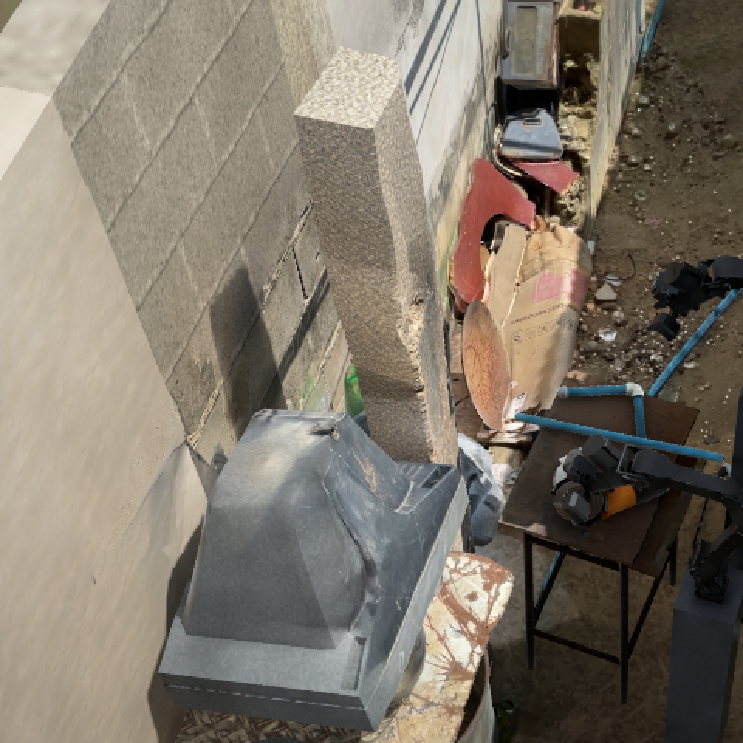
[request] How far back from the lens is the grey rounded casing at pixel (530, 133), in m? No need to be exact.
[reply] 5.3 metres
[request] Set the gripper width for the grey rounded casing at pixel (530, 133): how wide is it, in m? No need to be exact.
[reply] 0.2 metres
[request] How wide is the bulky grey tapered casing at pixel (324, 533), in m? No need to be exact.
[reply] 0.5 metres
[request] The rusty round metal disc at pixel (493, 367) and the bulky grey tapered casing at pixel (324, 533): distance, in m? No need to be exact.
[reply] 1.8 metres
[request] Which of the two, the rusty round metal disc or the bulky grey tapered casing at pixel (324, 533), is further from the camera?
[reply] the rusty round metal disc
